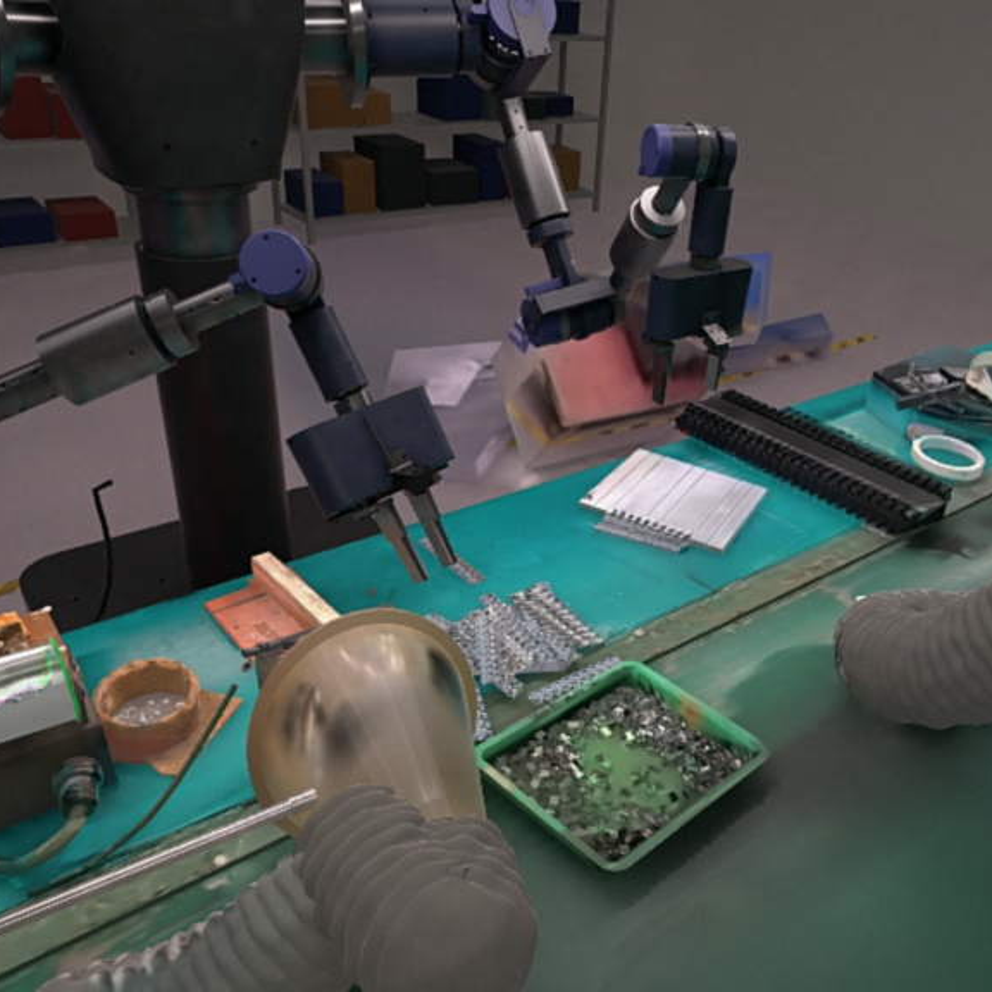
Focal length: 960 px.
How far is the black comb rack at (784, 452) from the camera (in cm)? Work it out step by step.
Physical span ≈ 39.1 cm
Edges: (687, 407), (940, 520)
Apparent span = √((940 − 687)² + (520 − 407)²) = 277 px
Distance from the camera = focal length × physical span / apparent span = 960 × 39.1 / 277 = 135.5 cm
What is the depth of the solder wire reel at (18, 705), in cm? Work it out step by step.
Physical span ≈ 5.9 cm
Edges: (3, 656), (28, 733)
Apparent span = √((28 − 3)² + (733 − 656)²) = 81 px
Distance from the camera = focal length × physical span / apparent span = 960 × 5.9 / 81 = 69.9 cm
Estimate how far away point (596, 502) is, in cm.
122.1
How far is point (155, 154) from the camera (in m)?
1.111
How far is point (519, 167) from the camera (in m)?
1.380
